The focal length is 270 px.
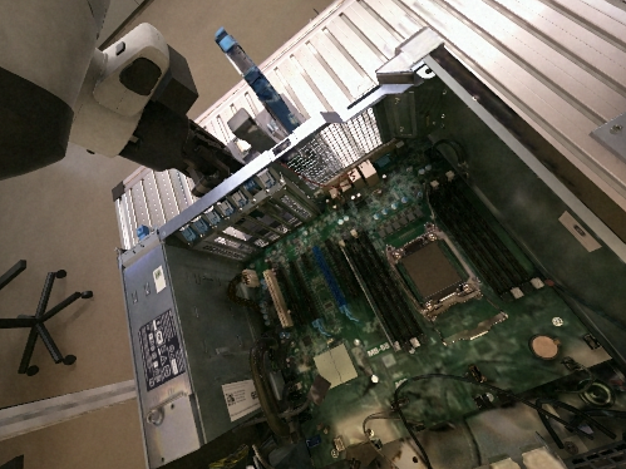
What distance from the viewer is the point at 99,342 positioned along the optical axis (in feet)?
4.998

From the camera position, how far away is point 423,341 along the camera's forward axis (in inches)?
11.89

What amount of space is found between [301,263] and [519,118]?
29.1 centimetres

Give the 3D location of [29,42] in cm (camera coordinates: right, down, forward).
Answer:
(-13.4, -9.1, 12.8)

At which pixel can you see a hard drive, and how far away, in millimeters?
[261, 85], 353 millimeters

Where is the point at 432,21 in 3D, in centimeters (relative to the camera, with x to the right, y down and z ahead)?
(19.3, -34.6, 44.4)

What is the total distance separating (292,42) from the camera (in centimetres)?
56.0

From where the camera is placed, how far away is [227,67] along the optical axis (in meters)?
1.695

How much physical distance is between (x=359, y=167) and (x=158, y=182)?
492mm

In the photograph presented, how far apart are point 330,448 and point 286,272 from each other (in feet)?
0.729

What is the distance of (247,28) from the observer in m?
1.714

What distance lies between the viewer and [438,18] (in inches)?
17.35

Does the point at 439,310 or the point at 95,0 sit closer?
the point at 95,0

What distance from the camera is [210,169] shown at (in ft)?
1.074

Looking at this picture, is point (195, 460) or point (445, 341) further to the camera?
point (195, 460)

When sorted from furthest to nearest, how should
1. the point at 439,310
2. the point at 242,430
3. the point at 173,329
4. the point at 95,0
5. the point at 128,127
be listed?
the point at 242,430, the point at 439,310, the point at 173,329, the point at 128,127, the point at 95,0

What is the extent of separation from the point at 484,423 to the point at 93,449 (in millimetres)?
1877

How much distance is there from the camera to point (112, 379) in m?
1.417
